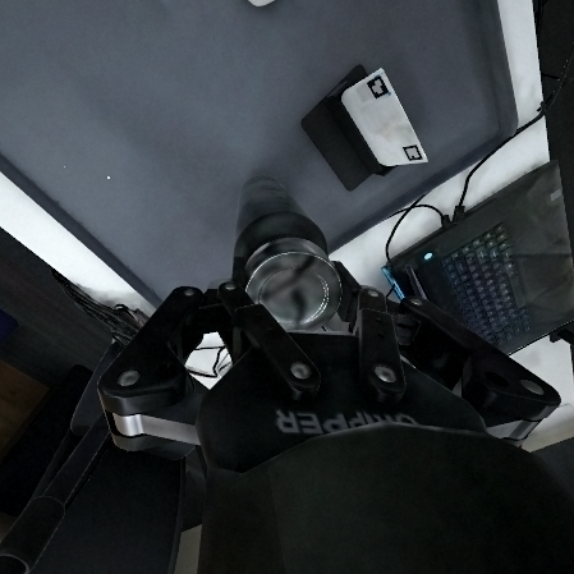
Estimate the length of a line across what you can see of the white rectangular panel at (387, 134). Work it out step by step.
Physical size ≈ 11.5 cm
Edges: (360, 82), (403, 163)
Size in the image = √((403 − 360)² + (163 − 82)²) = 92 px
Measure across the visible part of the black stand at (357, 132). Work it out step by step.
Physical size ≈ 13.5 cm
Edges: (329, 92), (387, 174)
Size in the image = √((387 − 329)² + (174 − 92)²) = 100 px
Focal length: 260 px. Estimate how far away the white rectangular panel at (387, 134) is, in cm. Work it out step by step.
Distance = focal length × physical size / size in the image = 260 × 11.5 / 92 = 32.5 cm
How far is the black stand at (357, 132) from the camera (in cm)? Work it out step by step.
Distance = focal length × physical size / size in the image = 260 × 13.5 / 100 = 35.1 cm
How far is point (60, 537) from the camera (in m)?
0.73
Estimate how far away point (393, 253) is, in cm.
47.1
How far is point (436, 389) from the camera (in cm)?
8.0
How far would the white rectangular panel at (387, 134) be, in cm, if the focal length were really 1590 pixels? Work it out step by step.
Distance = focal length × physical size / size in the image = 1590 × 11.5 / 92 = 198.8 cm
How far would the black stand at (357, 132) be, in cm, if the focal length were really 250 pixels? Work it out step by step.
Distance = focal length × physical size / size in the image = 250 × 13.5 / 100 = 33.8 cm
